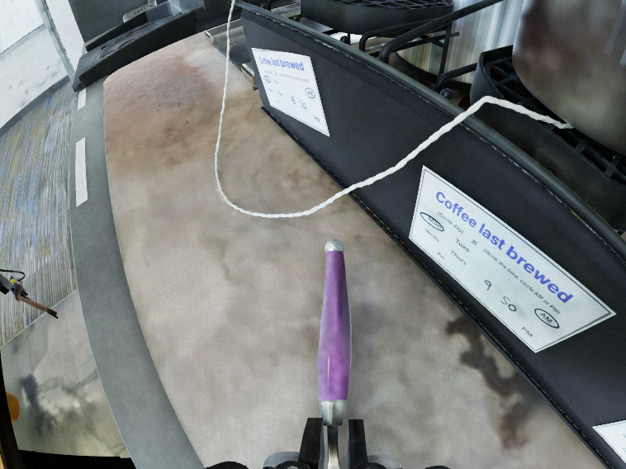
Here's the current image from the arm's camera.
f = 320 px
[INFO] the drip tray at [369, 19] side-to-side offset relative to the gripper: 19 mm right
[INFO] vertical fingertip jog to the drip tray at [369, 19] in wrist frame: 219 mm up
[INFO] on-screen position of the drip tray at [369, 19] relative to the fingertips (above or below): above
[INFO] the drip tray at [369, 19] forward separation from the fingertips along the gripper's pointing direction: 14 mm
